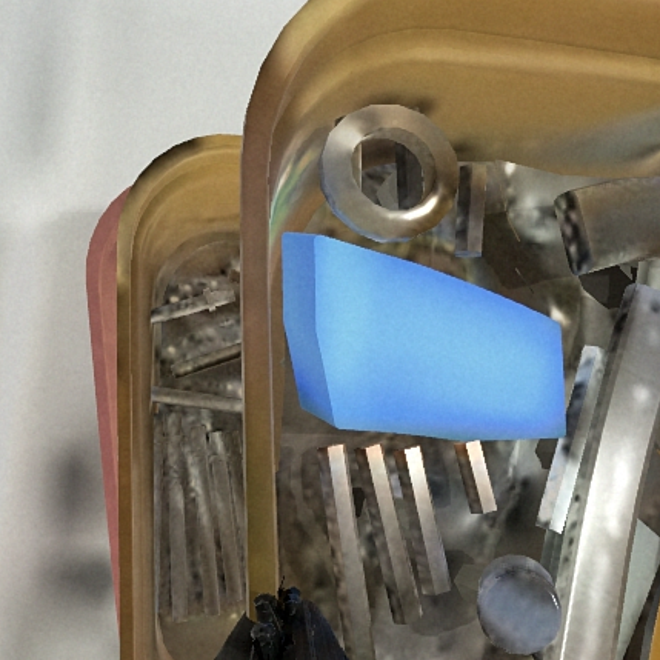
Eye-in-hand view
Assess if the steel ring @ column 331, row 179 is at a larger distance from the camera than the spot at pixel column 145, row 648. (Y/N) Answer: N
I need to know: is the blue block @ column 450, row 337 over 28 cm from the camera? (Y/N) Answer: N
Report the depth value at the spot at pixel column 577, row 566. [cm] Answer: 12.0 cm
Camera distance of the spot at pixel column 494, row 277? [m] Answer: 0.137 m
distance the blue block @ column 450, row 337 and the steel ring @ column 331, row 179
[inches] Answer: 1.3 in
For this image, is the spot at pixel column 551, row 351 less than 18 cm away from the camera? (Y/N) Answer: Y
